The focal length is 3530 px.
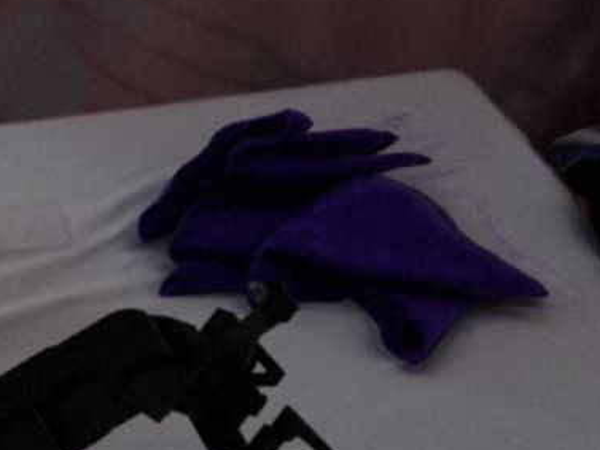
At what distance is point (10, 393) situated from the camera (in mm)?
2731

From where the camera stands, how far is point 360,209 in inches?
130.93

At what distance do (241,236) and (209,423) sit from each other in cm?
52.4

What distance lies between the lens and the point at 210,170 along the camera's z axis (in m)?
3.356

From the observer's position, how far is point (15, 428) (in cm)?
272.0

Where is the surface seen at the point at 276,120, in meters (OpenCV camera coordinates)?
(-0.023, -0.100, 3.378)

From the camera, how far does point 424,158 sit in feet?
11.304

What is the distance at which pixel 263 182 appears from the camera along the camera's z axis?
3326 mm

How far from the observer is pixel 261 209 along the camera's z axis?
3342 millimetres

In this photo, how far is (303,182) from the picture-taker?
10.993 feet

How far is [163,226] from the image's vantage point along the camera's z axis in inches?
131.88

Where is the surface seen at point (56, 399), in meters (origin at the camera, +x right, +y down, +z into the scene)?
(-0.188, 0.135, 2.726)

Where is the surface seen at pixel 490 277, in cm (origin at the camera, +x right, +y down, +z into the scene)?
(17.7, 4.9, 328.2)
